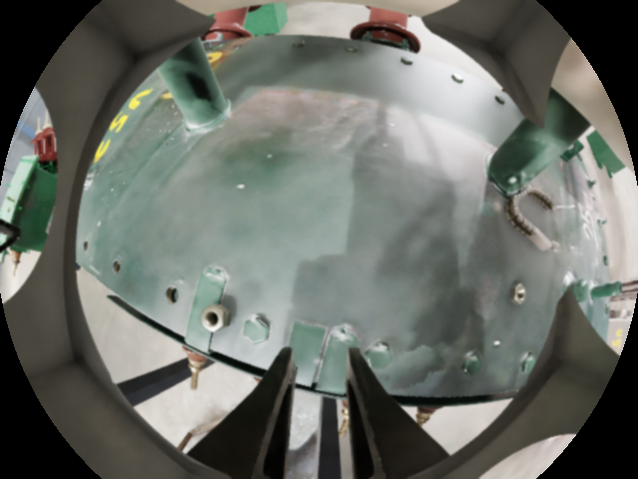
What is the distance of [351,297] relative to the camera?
0.135m

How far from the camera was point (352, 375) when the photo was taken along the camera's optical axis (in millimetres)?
72

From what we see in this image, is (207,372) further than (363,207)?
Yes

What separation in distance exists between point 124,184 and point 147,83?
8.97 inches

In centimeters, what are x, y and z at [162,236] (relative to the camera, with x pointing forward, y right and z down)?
(14.8, -12.5, -0.3)

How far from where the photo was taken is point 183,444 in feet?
2.084

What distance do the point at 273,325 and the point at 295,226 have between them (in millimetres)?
67

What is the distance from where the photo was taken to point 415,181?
0.159 metres

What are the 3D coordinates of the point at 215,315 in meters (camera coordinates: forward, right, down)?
(0.129, -0.068, 0.050)

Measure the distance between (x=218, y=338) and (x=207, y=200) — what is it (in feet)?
0.336

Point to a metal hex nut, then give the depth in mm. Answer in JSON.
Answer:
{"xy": [211, 327], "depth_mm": 116}

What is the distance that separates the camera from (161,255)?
0.471 ft

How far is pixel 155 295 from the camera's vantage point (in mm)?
135

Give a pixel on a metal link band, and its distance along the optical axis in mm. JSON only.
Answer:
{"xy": [518, 221], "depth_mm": 136}

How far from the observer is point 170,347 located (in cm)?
87.7

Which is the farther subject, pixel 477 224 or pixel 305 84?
pixel 305 84

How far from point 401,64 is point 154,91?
352 millimetres

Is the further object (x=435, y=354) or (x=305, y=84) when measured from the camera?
(x=305, y=84)

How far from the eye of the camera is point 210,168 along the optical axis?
0.540ft
